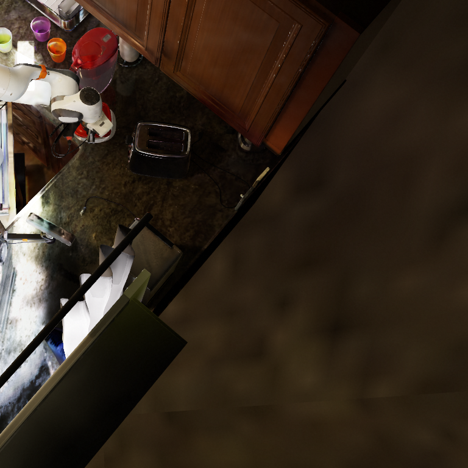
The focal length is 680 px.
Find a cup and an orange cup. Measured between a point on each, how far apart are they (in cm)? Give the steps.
Cup: pixel (2, 44), depth ≈ 280.8 cm
Orange cup: pixel (58, 47), depth ≈ 288.6 cm
Offset across the image ≈ 21.9 cm
Depth offset = 288.6 − 280.8 = 7.8 cm
Distance = √(offset across the image² + depth offset²) = √(21.9² + 7.8²) = 23.2 cm
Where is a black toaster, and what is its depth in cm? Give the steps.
Location: (173, 152)
Edge pixels: (155, 177), (160, 121)
Apparent size = √((160 − 155)² + (177 − 121)²) = 56 px
Real size ≈ 23.4 cm
Depth = focal length × real size / apparent size = 680 × 23.4 / 56 = 284.1 cm
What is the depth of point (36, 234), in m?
2.416
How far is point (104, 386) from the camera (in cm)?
139.1
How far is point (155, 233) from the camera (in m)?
1.358
